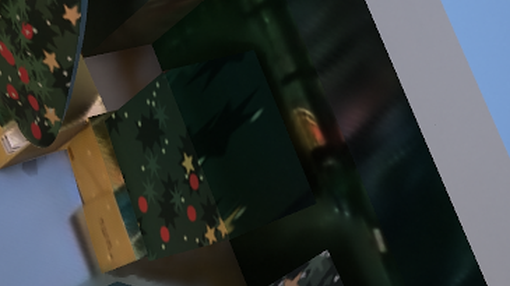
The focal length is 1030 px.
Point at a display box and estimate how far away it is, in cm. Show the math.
Location: (176, 143)
Opposite edges: (81, 201), (283, 120)
Size in the image = √((283 - 81)² + (201 - 120)²) = 218 px
Real size ≈ 14.5 cm
Depth = focal length · real size / size in the image = 1030 · 14.5 / 218 = 68.5 cm
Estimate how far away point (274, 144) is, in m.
0.661
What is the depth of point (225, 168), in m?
0.627
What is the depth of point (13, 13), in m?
0.596
